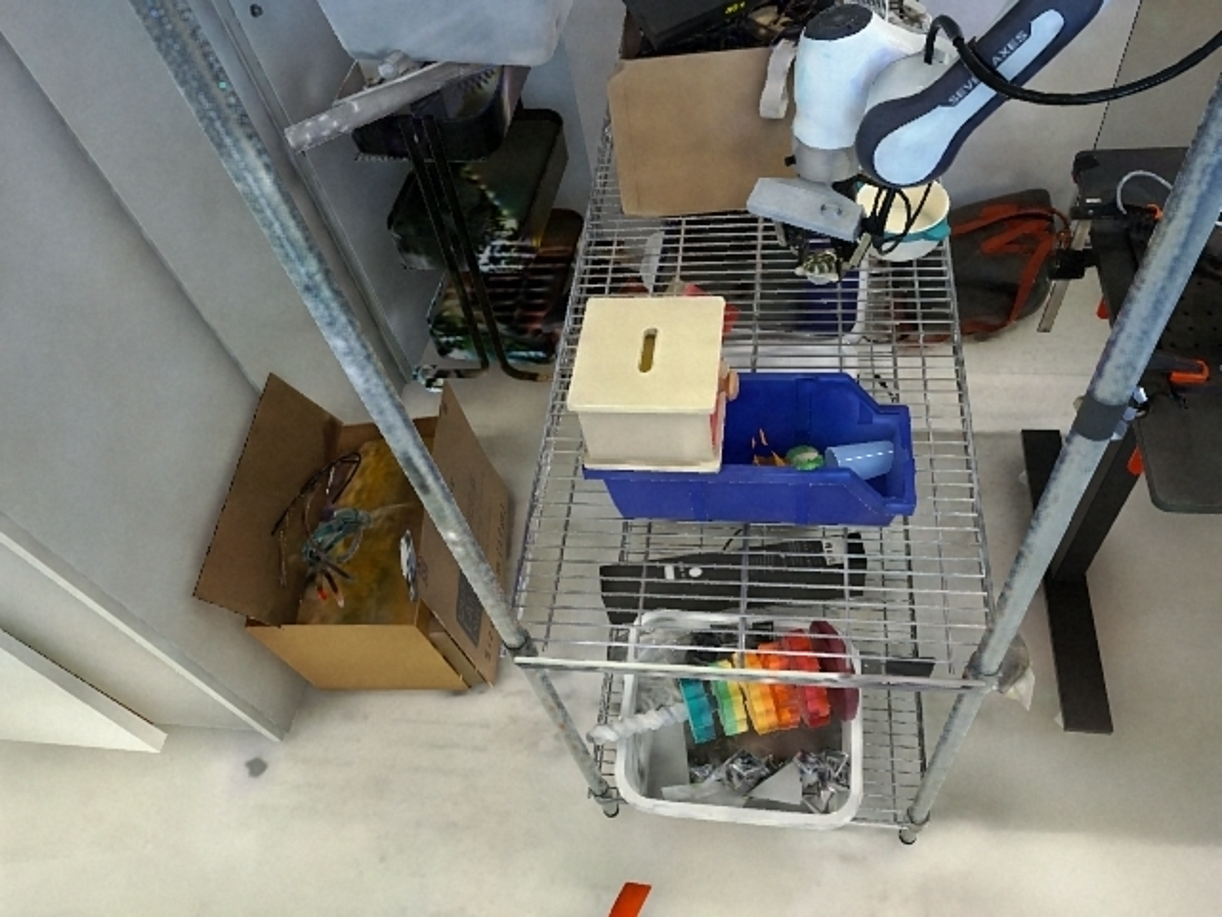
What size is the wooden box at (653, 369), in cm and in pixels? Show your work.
Actual span ≈ 18.2 cm
Edge pixels: (653, 298), (653, 469)
Span in the image = 469 − 298 = 171 px
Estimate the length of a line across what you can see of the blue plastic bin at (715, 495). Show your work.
Actual span ≈ 17.4 cm
Edge pixels: (749, 373), (749, 521)
Span in the image = 521 − 373 = 148 px
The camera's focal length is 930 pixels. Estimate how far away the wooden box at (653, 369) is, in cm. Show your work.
Depth = focal length × actual span / span in the image = 930 × 18.2 / 171 = 99.0 cm
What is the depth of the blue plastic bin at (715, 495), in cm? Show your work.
Depth = focal length × actual span / span in the image = 930 × 17.4 / 148 = 109.3 cm
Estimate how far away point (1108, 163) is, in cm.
130.9
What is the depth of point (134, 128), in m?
1.344
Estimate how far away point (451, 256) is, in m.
1.846
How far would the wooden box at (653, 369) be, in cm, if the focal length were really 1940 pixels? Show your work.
Depth = focal length × actual span / span in the image = 1940 × 18.2 / 171 = 206.5 cm
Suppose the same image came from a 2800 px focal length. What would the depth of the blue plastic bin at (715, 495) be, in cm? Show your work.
Depth = focal length × actual span / span in the image = 2800 × 17.4 / 148 = 329.2 cm
